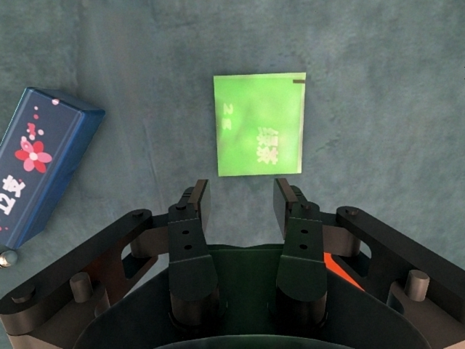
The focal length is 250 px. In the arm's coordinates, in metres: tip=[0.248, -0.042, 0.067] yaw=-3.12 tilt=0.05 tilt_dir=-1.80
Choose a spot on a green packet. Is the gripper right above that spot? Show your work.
Green packet: pixel (253, 138)
Where the gripper would land: (239, 160)
Offset right in the picture ≈ 0.013 m
Offset up in the picture ≈ 0.022 m
Picture right, in the arm's axes = (cos(yaw), sin(yaw)) = (cos(-3.12), sin(-3.12)) = (-1.000, -0.022)
Picture up, in the arm's axes = (-sin(yaw), cos(yaw)) = (0.022, -1.000)
Move = offset right × picture right + offset up × picture up = 0.013 × (-1.000, -0.022) + 0.022 × (0.022, -1.000) = (-0.013, -0.022) m
New position = tip + move = (0.248, -0.042) + (-0.013, -0.022) = (0.235, -0.064) m
Distance to move = √((-0.013)² + (-0.022)²) = 0.026 m
Lined up (within 0.02 m)? 0.026 ≥ 0.02, so no
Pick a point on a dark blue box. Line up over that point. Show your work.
Dark blue box: pixel (72, 167)
Where the gripper would land: (239, 160)
Offset right in the picture ≈ -0.169 m
Offset up in the picture ≈ -0.003 m
Picture right, in the arm's axes = (cos(yaw), sin(yaw)) = (cos(-3.12), sin(-3.12)) = (-1.000, -0.022)
Picture up, in the arm's axes = (-sin(yaw), cos(yaw)) = (0.022, -1.000)
Move = offset right × picture right + offset up × picture up = -0.169 × (-1.000, -0.022) + (-0.003) × (0.022, -1.000) = (0.169, 0.007) m
New position = tip + move = (0.248, -0.042) + (0.169, 0.007) = (0.417, -0.035) m
Distance to move = √(0.169² + 0.007²) = 0.169 m
Lined up before the move (within 0.02 m)? 0.169 ≥ 0.02, so no
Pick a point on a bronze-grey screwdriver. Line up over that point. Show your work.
Bronze-grey screwdriver: pixel (11, 257)
Where the gripper would land: (239, 160)
Offset right in the picture ≈ -0.262 m
Offset up in the picture ≈ -0.108 m
Picture right, in the arm's axes = (cos(yaw), sin(yaw)) = (cos(-3.12), sin(-3.12)) = (-1.000, -0.022)
Picture up, in the arm's axes = (-sin(yaw), cos(yaw)) = (0.022, -1.000)
Move = offset right × picture right + offset up × picture up = -0.262 × (-1.000, -0.022) + (-0.108) × (0.022, -1.000) = (0.260, 0.114) m
New position = tip + move = (0.248, -0.042) + (0.260, 0.114) = (0.508, 0.072) m
Distance to move = √(0.260² + 0.114²) = 0.284 m
Lined up before the move (within 0.02 m)? 0.284 ≥ 0.02, so no
